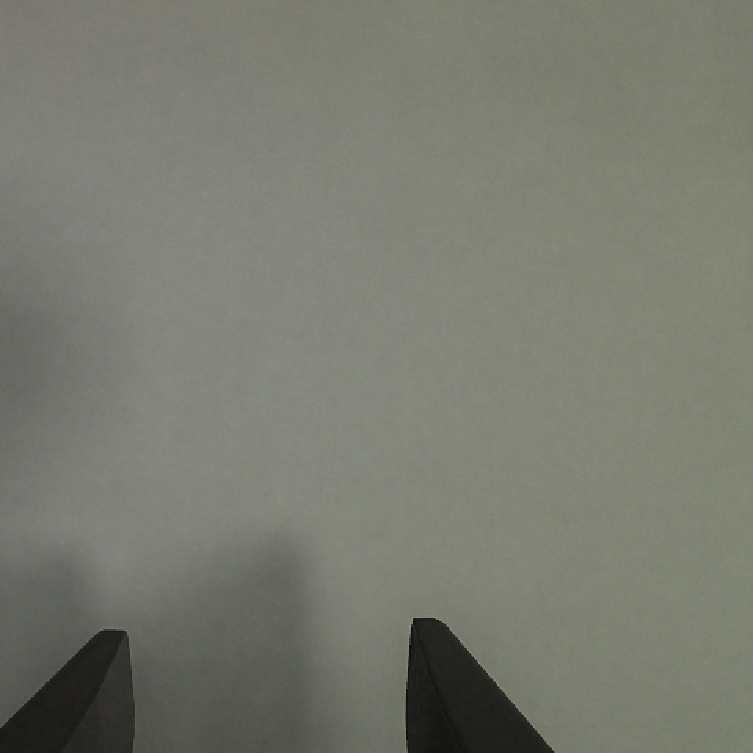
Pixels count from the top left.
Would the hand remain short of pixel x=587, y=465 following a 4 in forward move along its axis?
nope
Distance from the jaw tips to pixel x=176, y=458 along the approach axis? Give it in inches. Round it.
about 2 in
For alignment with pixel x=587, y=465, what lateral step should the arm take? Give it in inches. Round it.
right: 2 in
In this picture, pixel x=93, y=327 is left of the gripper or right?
left
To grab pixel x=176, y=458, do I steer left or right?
left
